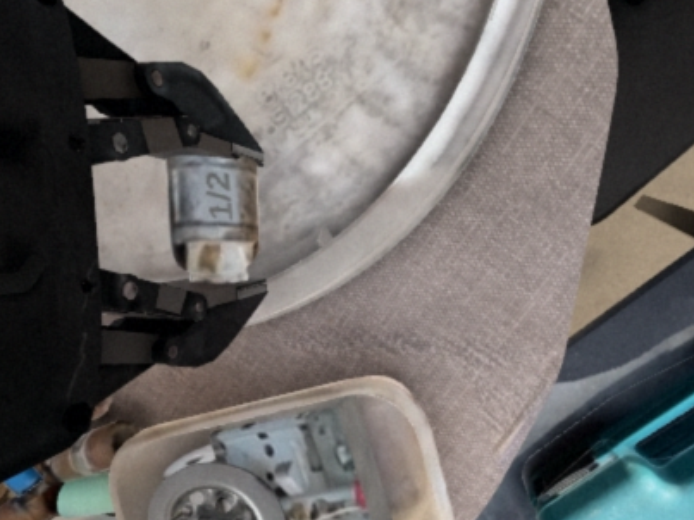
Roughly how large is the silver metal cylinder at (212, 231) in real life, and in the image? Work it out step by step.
Physical span ≈ 4.3 cm
Opposite edges: (211, 157), (214, 284)
Apparent span = √((214 − 211)² + (284 − 157)²) = 127 px
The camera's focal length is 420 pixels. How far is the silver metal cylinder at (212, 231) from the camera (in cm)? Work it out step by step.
Depth = focal length × physical span ÷ apparent span = 420 × 4.3 ÷ 127 = 14.2 cm
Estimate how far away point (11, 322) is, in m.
0.062
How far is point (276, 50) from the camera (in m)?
0.194
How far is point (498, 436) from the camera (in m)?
0.218
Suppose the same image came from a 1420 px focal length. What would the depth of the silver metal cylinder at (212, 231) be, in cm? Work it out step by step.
Depth = focal length × physical span ÷ apparent span = 1420 × 4.3 ÷ 127 = 48.1 cm
